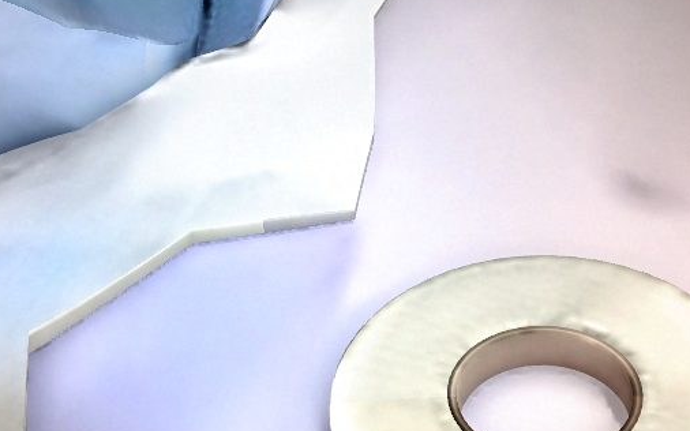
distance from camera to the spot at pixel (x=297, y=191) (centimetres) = 33.4
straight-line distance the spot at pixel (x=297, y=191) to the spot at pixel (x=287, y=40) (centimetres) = 8.4
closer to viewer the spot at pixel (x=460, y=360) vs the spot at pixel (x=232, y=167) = spot at pixel (x=460, y=360)
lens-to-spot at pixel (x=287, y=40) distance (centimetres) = 40.0
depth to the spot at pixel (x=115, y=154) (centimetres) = 35.2
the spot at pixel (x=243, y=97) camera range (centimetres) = 37.0
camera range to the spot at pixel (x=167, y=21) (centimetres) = 39.0
